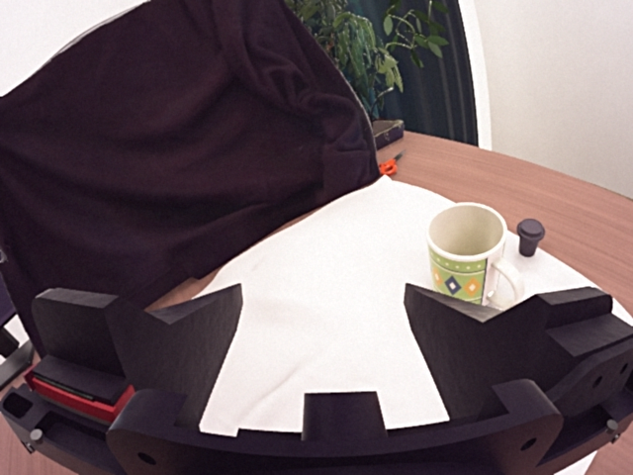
> What's the camera depth reading for the coffee cup at pixel (470, 266)?
A) 19.8 inches B) 9.1 inches C) 4.2 inches D) 1.9 inches
B
> If I'm looking through this camera, how far away is the small dark container at pixel (527, 249)?
A) 11.3 inches B) 3.5 inches C) 20.3 inches D) 6.3 inches
A
> the depth at point (199, 144)?
A) 16.3 inches B) 35.4 inches
A
> I wonder if point (453, 196) is further away from the camera than point (506, 250).
A) No B) Yes
B
> In terms of distance to the camera, which is greater: point (182, 276) or point (210, 15)?
A) point (210, 15) B) point (182, 276)
B
> Range to point (222, 31)?
A) 10.0 inches B) 14.1 inches
B
> How far off is point (14, 147) from whoever took this picture?
A) 29.9 inches B) 9.5 inches C) 16.9 inches D) 53.2 inches
B
